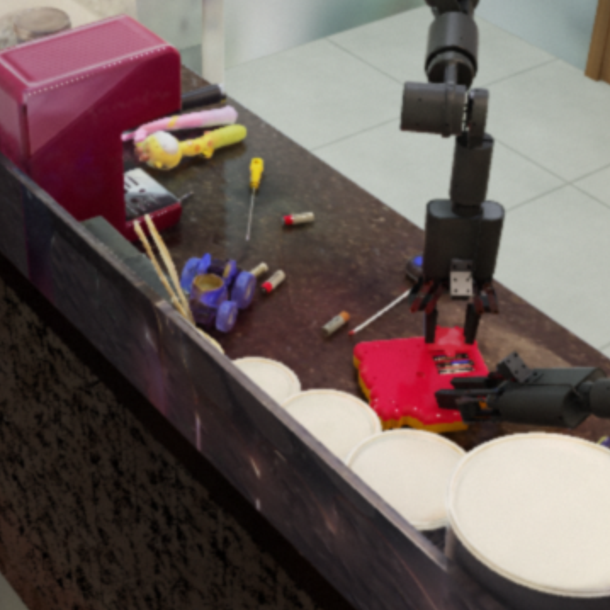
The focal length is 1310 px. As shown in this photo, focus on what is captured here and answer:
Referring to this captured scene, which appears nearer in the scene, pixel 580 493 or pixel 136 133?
pixel 580 493

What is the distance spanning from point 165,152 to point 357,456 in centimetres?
85.8

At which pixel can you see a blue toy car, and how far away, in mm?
(220, 277), 1855 mm

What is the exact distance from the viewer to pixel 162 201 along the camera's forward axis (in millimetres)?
2030

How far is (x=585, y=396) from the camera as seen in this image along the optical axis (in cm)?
151.8

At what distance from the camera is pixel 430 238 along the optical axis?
1654mm

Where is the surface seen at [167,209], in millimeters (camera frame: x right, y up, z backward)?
(-212, 147, -2014)

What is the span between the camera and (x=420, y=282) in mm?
1736

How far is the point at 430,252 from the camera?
1.666 meters

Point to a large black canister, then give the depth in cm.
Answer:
(605, 532), 125.4 cm

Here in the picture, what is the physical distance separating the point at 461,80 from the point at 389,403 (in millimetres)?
419

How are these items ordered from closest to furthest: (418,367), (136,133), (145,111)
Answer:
(418,367) → (145,111) → (136,133)

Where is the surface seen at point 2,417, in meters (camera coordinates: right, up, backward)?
(-0.641, -0.238, -2.776)

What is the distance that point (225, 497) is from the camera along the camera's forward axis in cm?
162.9

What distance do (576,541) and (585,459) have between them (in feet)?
0.373

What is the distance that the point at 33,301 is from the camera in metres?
1.926

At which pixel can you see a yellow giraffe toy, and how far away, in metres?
(163, 145), 2.142 metres

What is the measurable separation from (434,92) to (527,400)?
0.378 metres

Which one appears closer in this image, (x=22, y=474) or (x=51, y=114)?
(x=51, y=114)

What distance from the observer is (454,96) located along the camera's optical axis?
1534 mm
